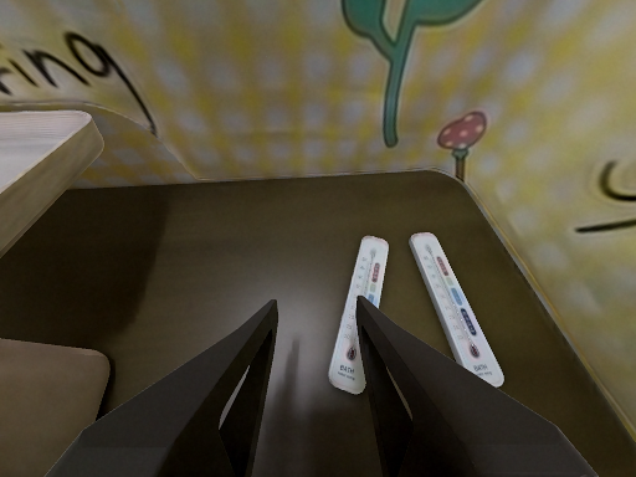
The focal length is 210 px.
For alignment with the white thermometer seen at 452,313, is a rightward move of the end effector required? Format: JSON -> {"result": true}
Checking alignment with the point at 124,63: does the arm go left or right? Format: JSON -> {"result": "left"}
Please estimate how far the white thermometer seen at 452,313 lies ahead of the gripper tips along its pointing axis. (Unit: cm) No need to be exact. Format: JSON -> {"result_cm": 6}
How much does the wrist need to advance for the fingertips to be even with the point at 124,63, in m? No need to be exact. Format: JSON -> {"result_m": 0.11}
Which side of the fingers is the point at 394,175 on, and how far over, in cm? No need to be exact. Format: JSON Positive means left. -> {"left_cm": -11}
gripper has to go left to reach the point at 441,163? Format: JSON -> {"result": false}
